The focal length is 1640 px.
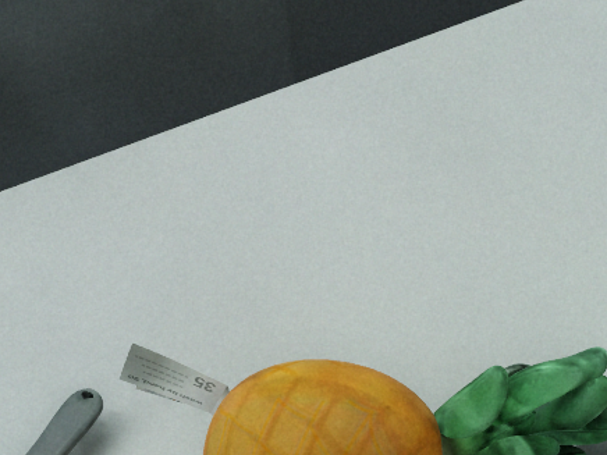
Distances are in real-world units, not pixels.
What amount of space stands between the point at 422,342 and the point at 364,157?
127 millimetres

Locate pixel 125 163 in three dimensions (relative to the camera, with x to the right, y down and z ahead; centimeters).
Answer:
(-9.7, -3.5, 88.7)

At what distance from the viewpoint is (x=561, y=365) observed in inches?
26.38

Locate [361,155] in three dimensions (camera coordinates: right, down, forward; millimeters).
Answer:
(30, -37, 850)

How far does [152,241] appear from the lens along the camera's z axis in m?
0.844

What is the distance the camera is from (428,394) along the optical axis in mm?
742

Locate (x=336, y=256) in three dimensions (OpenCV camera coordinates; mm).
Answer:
(16, 14, 809)

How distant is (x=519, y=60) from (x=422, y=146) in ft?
0.243

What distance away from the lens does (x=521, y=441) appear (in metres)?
0.662

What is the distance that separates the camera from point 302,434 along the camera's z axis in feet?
2.115

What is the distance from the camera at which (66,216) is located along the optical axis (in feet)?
2.857

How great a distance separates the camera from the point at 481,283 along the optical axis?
0.777 metres

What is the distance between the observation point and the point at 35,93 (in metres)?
1.479

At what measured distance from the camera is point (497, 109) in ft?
2.787
